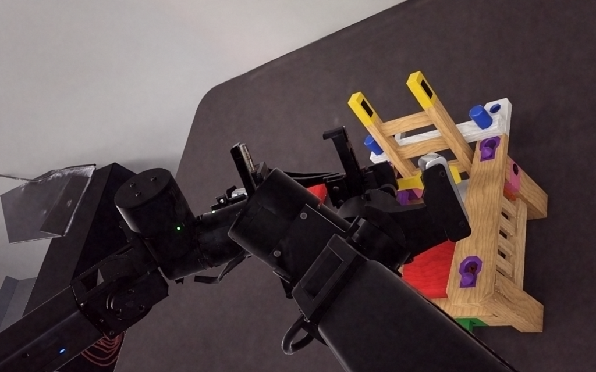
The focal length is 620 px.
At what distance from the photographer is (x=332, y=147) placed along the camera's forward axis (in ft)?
3.50

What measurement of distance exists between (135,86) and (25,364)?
1057 mm

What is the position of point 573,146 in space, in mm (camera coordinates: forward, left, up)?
(750, -331, 48)

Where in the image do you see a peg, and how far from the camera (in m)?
(476, 112), 0.667 m

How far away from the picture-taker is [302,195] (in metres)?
0.44

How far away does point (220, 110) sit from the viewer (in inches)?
55.25

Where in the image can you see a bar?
(468, 132)

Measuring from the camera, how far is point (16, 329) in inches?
24.44

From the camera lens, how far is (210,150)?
1353 millimetres

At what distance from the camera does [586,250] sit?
681 mm

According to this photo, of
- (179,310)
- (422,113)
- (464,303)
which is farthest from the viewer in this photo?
(179,310)

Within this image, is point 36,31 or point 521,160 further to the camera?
point 36,31

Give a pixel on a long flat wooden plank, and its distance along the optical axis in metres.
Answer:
(488, 188), 0.649 metres

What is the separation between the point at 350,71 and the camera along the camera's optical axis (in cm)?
113.1

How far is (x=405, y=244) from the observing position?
48.5 cm

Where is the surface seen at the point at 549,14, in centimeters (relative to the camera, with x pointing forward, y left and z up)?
(86.9, -34.9, 23.8)

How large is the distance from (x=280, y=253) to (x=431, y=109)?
318 mm

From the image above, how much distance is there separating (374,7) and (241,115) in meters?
0.36

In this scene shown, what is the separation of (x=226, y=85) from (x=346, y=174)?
0.96 m

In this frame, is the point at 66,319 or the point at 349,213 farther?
the point at 66,319
